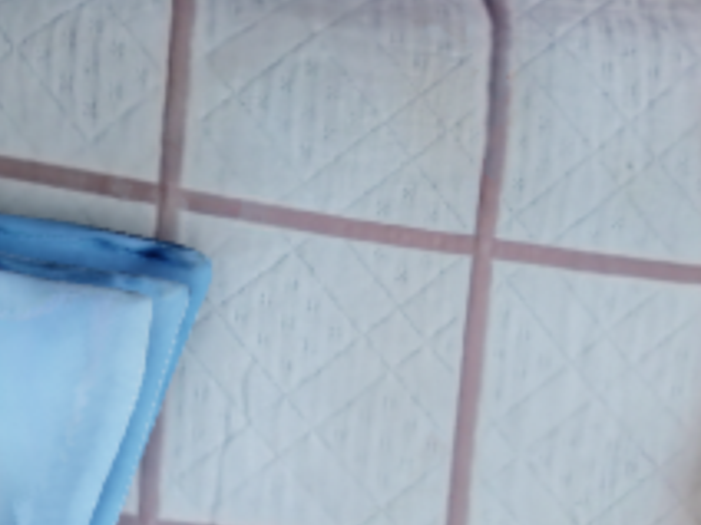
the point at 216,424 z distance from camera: 97.9 cm
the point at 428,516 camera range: 100.2 cm
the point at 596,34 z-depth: 99.6 cm
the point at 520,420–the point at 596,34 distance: 20.9 cm
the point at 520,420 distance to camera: 99.4 cm
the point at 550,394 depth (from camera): 99.3 cm
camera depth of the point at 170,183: 96.2 cm
